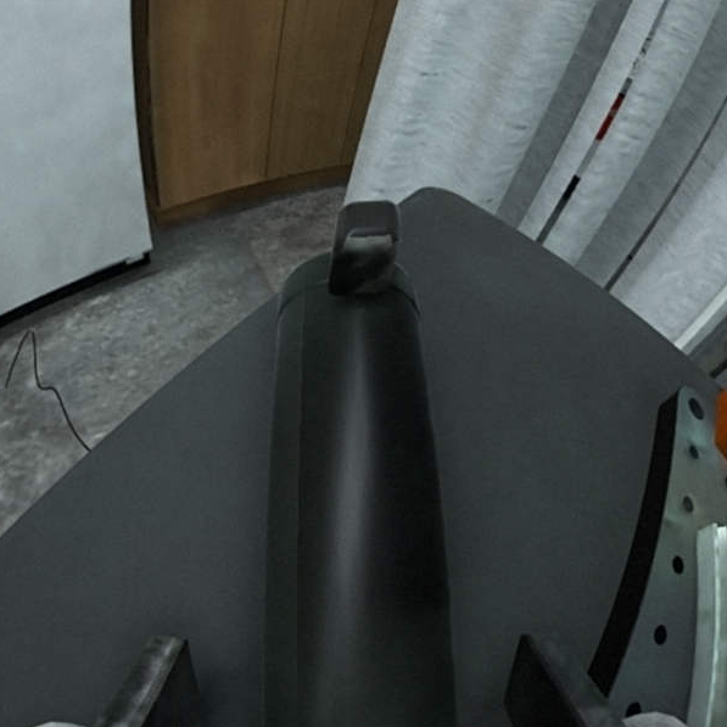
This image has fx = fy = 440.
How much is the distance from the black cylinder at pixel (334, 590) to the brown wooden panel at pixel (201, 61), in millimeters? Write numbers in words. one thousand one hundred ninety-four millimetres
What's the camera's distance to the spot at (155, 287), in millimeters? Write numbers in words. one thousand one hundred thirty millimetres
how about the brown wooden panel at pixel (201, 61), is it farther than 2100 millimetres from the camera
Reply YES or NO. NO
